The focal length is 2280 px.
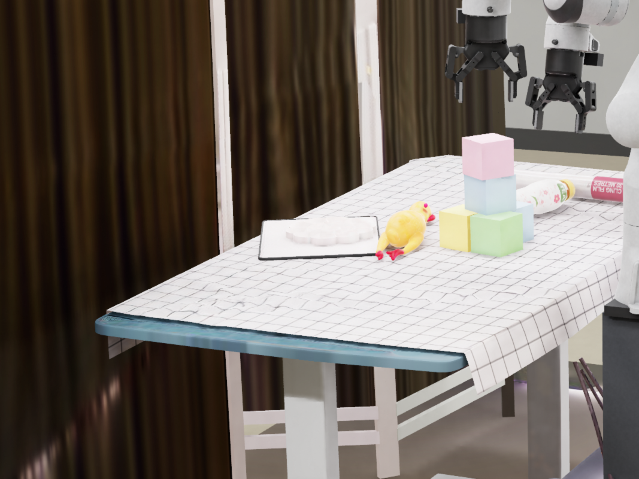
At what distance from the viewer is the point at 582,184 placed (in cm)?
466.4

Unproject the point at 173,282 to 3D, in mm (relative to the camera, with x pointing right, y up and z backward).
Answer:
(-267, -79, -4160)

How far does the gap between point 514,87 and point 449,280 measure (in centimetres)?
37.5

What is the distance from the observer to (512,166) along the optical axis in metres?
4.282

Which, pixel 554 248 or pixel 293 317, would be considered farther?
pixel 554 248

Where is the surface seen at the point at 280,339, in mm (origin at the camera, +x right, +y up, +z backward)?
(-65, -167, -3806)

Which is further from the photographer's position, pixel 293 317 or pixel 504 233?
pixel 504 233

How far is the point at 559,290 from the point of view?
4009 mm

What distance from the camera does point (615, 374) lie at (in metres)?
3.885

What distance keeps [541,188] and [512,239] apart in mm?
306

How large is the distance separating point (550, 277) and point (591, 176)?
0.620 meters

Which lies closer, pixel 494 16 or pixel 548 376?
pixel 494 16

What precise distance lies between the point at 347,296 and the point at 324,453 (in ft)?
0.925

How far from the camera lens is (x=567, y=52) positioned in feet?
14.719

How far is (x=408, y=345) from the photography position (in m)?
3.722

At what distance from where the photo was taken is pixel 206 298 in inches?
159.59

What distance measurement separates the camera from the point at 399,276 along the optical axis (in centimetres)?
414.9

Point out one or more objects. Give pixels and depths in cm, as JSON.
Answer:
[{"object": "green cube", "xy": [509, 227], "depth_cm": 425.9}, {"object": "blue cube", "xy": [485, 197], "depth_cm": 427.1}, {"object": "white paint palette", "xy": [354, 227], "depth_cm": 445.3}, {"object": "pink cube", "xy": [476, 155], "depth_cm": 426.2}, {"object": "yellow cube", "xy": [453, 236], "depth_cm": 431.5}]
